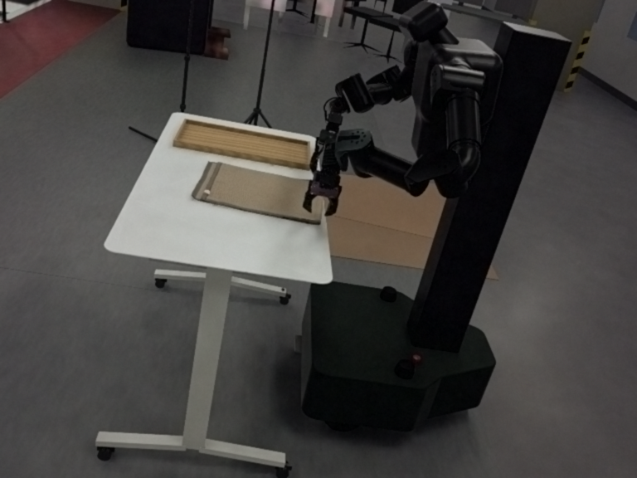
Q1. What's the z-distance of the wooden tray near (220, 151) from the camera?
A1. Relative to the camera, the wooden tray near (220, 151) sits at a depth of 2.4 m.

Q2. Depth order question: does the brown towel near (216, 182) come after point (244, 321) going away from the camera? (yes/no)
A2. no

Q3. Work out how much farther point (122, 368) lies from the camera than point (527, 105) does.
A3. The additional distance from the camera to point (122, 368), beyond point (527, 105), is 0.5 m.

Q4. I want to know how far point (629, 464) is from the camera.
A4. Point (629, 464) lies at roughly 2.5 m from the camera.

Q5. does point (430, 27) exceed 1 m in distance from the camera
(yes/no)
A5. yes

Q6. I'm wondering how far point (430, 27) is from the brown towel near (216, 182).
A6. Point (430, 27) lies at a distance from the brown towel near (216, 182) of about 0.8 m.

